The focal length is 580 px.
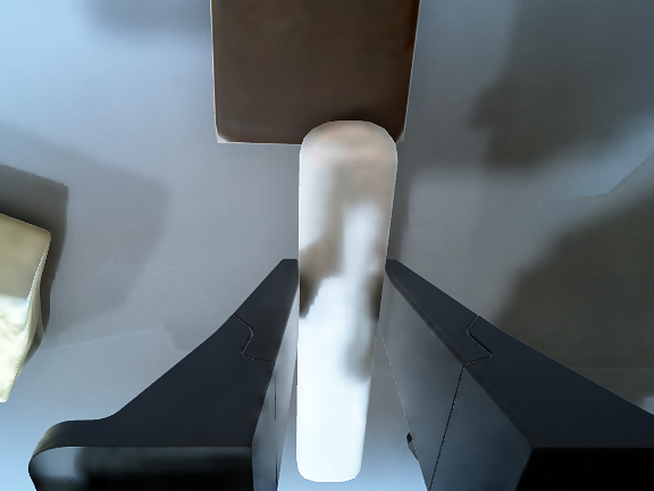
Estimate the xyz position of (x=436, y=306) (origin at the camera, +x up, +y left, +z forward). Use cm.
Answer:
(-1.2, -2.1, 11.4)

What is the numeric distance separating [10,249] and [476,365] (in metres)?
0.136

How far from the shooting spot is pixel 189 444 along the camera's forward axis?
0.230 ft

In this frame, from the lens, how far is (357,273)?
0.129 meters

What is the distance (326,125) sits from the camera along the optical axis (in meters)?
0.116

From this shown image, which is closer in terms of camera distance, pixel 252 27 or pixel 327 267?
pixel 252 27

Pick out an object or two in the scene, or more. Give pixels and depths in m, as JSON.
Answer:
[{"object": "kitchen knife", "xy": [326, 51], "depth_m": 0.109}]

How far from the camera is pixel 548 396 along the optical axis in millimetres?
83

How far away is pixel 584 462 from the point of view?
0.246 feet

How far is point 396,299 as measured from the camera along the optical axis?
0.124 meters

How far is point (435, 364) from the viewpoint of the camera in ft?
0.342

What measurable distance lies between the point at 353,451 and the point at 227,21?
0.122m

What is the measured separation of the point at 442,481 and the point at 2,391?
0.471ft

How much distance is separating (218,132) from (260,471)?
6.7cm

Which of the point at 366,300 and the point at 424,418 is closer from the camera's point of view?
the point at 424,418

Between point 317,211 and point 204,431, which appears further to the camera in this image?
point 317,211

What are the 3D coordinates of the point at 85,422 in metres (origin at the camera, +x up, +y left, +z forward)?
(-0.023, 0.031, 0.073)

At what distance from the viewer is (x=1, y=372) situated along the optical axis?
0.563 feet
